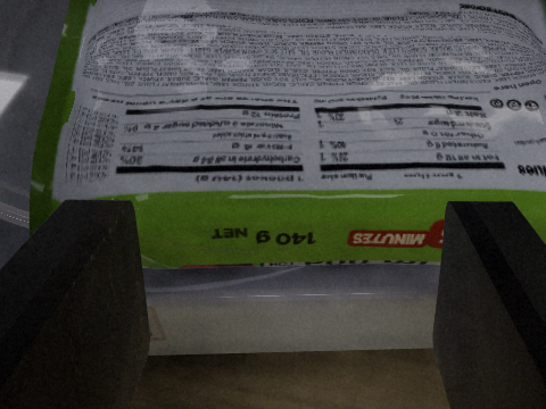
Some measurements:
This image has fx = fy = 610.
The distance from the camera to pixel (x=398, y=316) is 18.0cm.
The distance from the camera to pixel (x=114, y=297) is 6.5cm.
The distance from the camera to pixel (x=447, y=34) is 18.1cm.
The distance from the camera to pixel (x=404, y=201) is 15.1cm.
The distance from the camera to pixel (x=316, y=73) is 17.2cm.
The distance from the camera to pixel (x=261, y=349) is 19.7cm.
